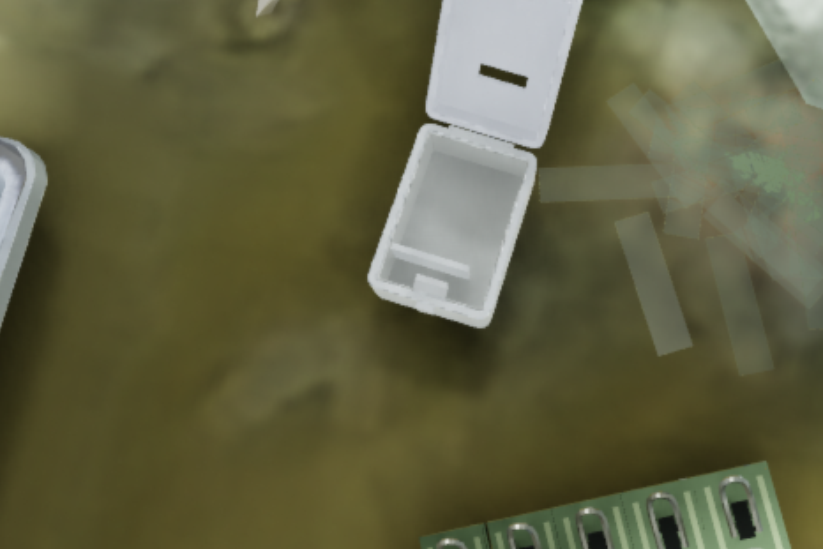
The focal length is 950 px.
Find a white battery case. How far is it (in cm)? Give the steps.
Location: (468, 188)
Edge pixels: (421, 127), (535, 157)
Apparent size = √((535 − 421)² + (157 − 127)²) = 118 px
Real size ≈ 1.8 cm
Depth = focal length × real size / apparent size = 950 × 1.8 / 118 = 14.5 cm
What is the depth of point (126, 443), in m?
0.140
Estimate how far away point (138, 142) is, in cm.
15.3
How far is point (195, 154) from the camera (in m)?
0.153
